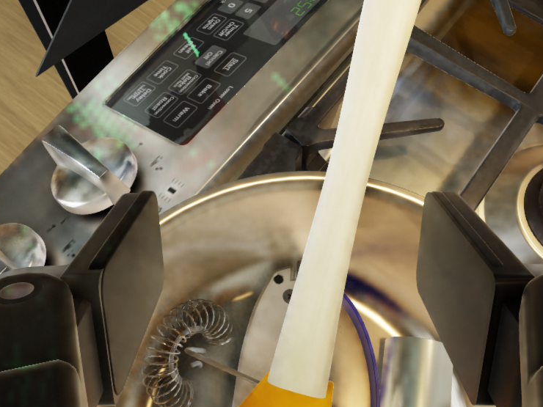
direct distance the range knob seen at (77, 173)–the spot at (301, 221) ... 155 mm
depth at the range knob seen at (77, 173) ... 314 mm
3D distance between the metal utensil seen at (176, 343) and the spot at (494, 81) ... 243 mm
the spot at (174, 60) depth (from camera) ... 390 mm
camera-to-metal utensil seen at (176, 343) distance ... 235 mm
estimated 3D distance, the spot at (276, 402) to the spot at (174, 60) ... 269 mm
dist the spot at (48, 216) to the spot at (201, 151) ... 98 mm
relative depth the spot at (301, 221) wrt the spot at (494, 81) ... -115 mm
